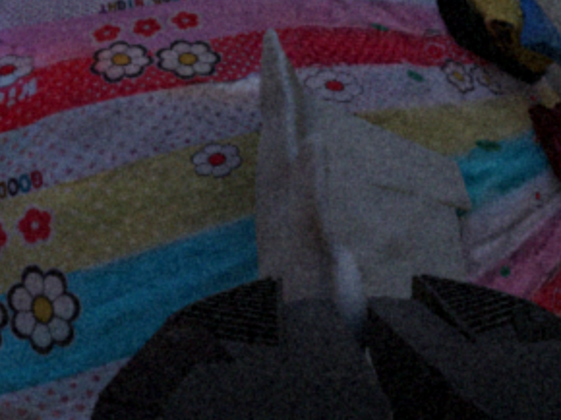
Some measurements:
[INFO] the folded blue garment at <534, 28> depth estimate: 55.5 centimeters
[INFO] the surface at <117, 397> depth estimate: 3.7 centimeters
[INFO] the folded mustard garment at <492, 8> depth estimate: 59.3 centimeters
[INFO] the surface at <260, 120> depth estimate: 44.3 centimeters
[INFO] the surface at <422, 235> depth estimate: 43.7 centimeters
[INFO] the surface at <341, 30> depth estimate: 57.5 centimeters
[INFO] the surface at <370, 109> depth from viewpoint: 50.4 centimeters
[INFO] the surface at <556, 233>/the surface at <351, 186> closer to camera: The surface at <351, 186>
